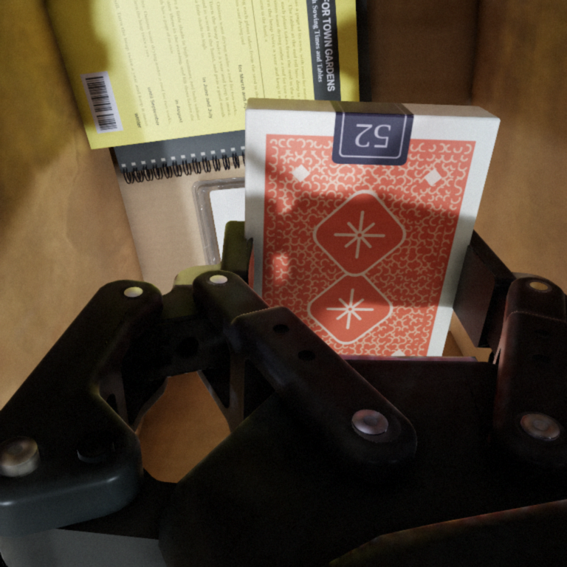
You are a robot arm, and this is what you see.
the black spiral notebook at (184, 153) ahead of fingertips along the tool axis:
27.8cm
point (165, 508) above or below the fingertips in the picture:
below
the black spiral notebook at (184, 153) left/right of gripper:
left
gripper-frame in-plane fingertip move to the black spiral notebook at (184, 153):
left 9.2cm, then down 4.2cm
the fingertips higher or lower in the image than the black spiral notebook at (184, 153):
lower
